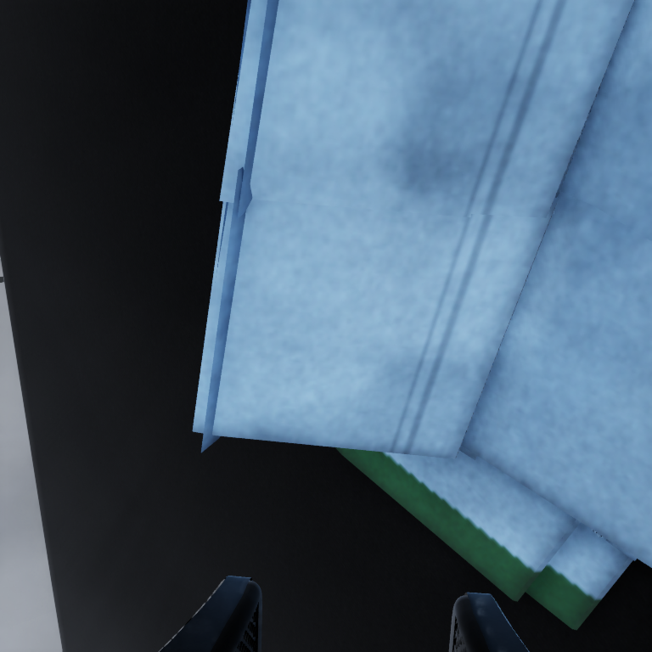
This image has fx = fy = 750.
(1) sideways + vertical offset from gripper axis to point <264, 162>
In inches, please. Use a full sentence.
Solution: Lining the jaws up with point <264, 162> requires a translation of 0.8 inches left and 2.8 inches up.
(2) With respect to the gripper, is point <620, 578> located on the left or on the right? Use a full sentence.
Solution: Measured against the claw, point <620, 578> lies right.
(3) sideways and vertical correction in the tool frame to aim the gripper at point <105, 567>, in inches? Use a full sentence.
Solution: Aligning the claw with point <105, 567> in the tool frame takes 6.4 inches left and 6.9 inches down.
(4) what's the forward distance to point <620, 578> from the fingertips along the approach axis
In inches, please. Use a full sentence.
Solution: Point <620, 578> lies ahead of the gripper tips, along the gripper axis, by 3.5 inches.
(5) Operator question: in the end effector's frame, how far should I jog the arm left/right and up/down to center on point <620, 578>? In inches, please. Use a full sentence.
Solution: Aligning the claw with point <620, 578> in the gripper's frame takes 2.8 inches right and 1.7 inches down.
